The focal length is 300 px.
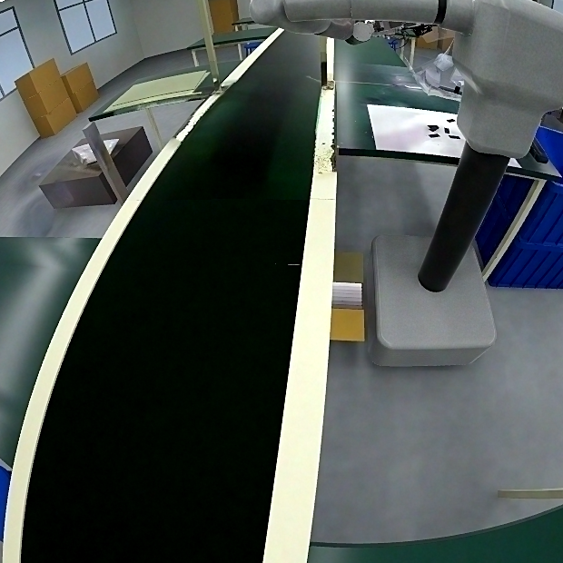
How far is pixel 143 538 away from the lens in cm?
31.3

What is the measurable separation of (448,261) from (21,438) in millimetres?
1236

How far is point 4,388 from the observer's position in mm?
457

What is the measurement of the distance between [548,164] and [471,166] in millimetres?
472

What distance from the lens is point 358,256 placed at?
3.814 ft

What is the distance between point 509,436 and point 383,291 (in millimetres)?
864

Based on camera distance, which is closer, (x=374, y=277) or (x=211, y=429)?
(x=211, y=429)

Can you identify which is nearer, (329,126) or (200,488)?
(200,488)

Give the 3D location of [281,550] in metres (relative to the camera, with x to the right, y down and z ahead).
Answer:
(-0.004, 0.371, 0.300)

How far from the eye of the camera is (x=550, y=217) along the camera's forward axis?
0.868 metres

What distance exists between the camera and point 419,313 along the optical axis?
99.3 centimetres

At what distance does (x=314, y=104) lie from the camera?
0.982m

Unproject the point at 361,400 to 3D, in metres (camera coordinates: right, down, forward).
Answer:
(0.311, 0.475, 1.103)

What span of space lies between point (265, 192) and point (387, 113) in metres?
0.587

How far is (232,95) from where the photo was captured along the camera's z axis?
1122mm

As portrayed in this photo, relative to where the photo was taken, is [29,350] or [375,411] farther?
[375,411]

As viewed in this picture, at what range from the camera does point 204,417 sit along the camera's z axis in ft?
1.405
